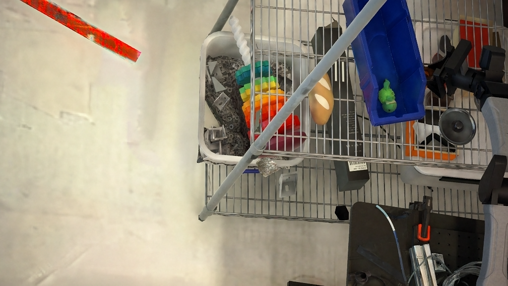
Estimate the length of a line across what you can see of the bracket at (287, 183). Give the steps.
Actual size ~ 7.1 cm
Edges: (287, 172), (289, 196)
Apparent size = sqrt((289 - 287)**2 + (196 - 172)**2) = 24 px
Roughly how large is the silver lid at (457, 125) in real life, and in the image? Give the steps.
Actual size ~ 9.8 cm
Edges: (457, 107), (457, 145)
Apparent size = 145 - 107 = 38 px
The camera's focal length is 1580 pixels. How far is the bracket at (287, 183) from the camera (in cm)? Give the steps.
Depth = focal length * actual size / apparent size = 1580 * 7.1 / 24 = 467.4 cm
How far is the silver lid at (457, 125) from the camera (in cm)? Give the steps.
Depth = focal length * actual size / apparent size = 1580 * 9.8 / 38 = 407.5 cm
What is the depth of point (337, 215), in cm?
373.0
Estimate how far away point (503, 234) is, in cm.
364.3
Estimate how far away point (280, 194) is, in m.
4.42
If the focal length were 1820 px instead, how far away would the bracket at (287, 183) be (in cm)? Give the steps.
Depth = focal length * actual size / apparent size = 1820 * 7.1 / 24 = 538.4 cm
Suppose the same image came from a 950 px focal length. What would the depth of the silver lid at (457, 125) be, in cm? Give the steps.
Depth = focal length * actual size / apparent size = 950 * 9.8 / 38 = 245.0 cm
